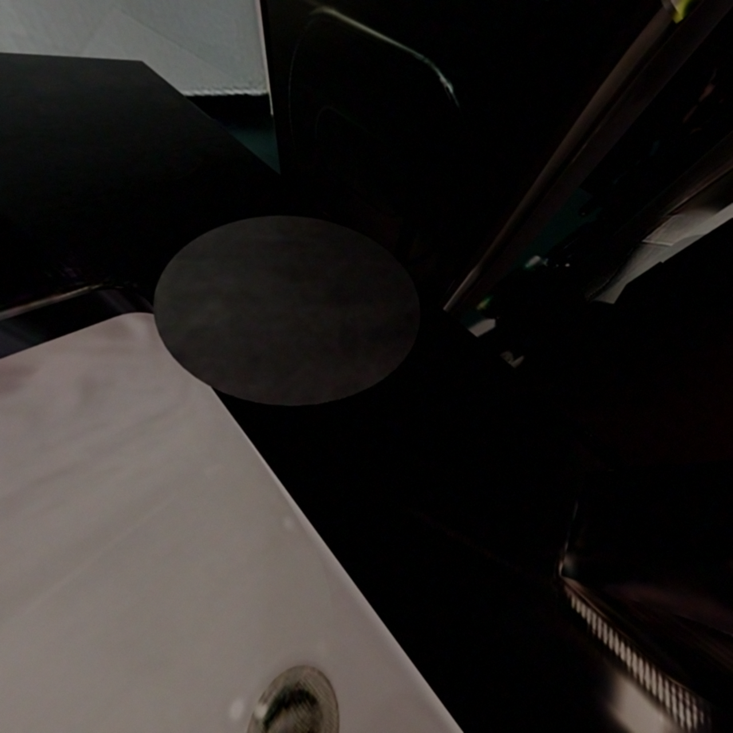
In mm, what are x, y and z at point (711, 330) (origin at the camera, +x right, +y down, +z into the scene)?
(345, -36, 227)

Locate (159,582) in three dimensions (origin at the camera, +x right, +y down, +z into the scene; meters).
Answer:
(-0.137, 0.143, 0.150)

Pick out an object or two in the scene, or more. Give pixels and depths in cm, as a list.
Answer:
- grey disc (294, 289): 6.8 cm

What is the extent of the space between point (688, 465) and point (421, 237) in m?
0.377

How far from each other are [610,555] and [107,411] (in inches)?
8.94

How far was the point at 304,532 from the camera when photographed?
18.0 centimetres

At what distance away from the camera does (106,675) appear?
133 mm

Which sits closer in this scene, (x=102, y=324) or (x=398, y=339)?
(x=398, y=339)

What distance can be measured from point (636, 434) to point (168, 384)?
380mm

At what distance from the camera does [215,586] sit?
160 mm

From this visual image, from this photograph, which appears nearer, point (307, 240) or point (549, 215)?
point (307, 240)

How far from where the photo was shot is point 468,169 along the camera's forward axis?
0.274 meters

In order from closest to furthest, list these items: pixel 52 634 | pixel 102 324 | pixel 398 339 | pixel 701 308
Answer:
pixel 398 339, pixel 102 324, pixel 52 634, pixel 701 308

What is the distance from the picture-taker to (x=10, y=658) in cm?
12.1

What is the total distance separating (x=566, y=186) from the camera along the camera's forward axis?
47.9 centimetres

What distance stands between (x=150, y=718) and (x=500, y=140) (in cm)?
53.5

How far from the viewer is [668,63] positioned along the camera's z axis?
1.145ft

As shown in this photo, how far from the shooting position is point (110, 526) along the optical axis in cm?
14.1
